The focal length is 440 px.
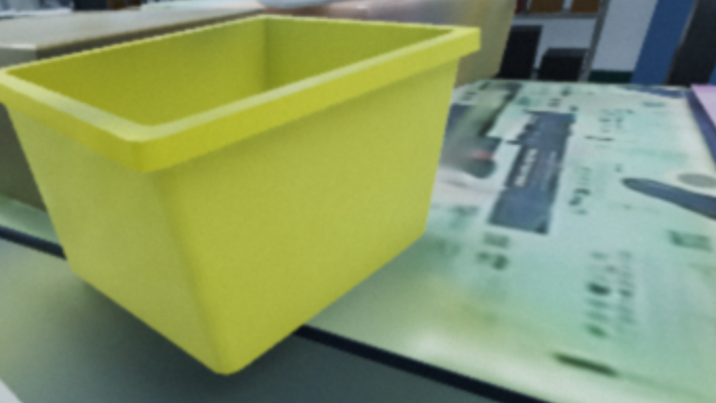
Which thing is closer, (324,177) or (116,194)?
(116,194)

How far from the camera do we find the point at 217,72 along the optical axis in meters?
0.222

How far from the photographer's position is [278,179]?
0.384 feet

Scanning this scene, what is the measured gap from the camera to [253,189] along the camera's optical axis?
0.110 meters

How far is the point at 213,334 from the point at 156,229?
0.034 metres

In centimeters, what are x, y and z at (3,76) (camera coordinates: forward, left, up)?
(14.1, 11.9, 4.2)

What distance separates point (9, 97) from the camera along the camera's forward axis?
127mm

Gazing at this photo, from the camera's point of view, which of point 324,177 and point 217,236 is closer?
point 217,236

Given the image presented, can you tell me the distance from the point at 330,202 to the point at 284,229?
0.021 meters

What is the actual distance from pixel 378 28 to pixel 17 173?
0.651 ft

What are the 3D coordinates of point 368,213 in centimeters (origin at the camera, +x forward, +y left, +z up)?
(16.1, -0.3, -0.5)

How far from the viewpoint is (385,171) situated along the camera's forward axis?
0.531ft

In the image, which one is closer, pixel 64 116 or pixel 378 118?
pixel 64 116

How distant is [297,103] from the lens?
0.355 ft

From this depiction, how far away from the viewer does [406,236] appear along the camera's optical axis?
193mm

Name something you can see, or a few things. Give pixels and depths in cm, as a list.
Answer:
- yellow box (187, 192): 9.4 cm

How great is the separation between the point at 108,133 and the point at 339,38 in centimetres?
14.6

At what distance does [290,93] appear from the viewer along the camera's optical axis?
0.349ft
